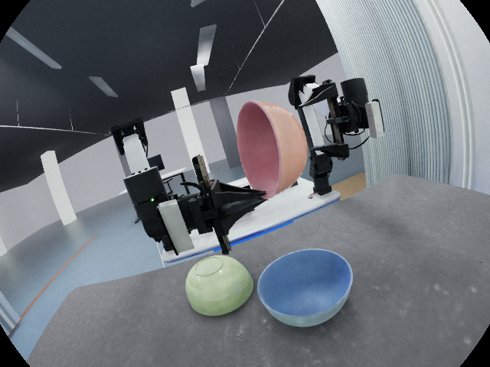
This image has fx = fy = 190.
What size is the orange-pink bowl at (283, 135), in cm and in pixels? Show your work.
True size ≈ 12.2 cm
Edges: (265, 101), (280, 193)
Size in pixels = √((280 - 265)² + (193 - 101)²) = 93 px
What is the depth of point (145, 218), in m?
0.271
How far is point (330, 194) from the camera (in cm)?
68.7
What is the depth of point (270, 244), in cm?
50.4
